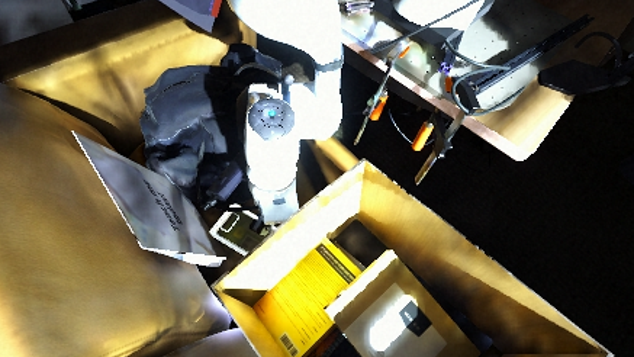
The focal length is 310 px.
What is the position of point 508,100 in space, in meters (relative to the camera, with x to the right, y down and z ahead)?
(0.351, -0.142, 0.602)

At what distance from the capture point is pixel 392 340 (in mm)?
522

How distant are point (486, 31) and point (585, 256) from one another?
114.7 centimetres

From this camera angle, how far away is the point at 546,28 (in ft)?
2.48

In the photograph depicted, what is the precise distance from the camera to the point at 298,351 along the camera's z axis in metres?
0.55

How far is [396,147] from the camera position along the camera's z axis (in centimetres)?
150.1

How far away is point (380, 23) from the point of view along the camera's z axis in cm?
68.7

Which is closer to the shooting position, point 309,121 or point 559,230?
point 309,121

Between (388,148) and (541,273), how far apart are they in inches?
30.95

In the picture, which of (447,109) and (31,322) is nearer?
(31,322)

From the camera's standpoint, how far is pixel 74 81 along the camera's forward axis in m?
0.63

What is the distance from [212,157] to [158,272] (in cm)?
31.4

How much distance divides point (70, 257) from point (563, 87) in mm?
857

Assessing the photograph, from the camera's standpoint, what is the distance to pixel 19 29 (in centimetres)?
148.3

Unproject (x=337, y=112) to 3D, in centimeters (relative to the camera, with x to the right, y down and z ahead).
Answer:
(3.2, -11.0, 52.8)

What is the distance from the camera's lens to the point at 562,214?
1428 mm

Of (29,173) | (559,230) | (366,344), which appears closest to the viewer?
(29,173)
